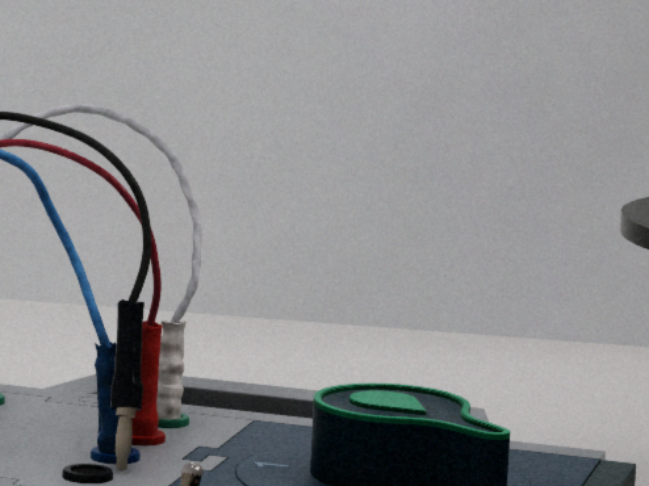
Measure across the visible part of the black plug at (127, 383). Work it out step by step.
Real size: about 4.6 cm
Edge pixels: (121, 471), (133, 300)
Apparent size = sqrt((133 - 121)^2 + (471 - 300)^2) = 171 px
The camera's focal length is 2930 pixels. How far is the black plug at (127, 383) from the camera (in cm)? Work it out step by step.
Depth = focal length * real size / apparent size = 2930 * 4.6 / 171 = 78.8 cm
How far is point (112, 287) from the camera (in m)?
1.42
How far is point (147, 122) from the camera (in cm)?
141.7
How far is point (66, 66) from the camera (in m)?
1.42
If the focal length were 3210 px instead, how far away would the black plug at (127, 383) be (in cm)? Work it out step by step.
Depth = focal length * real size / apparent size = 3210 * 4.6 / 171 = 86.4 cm
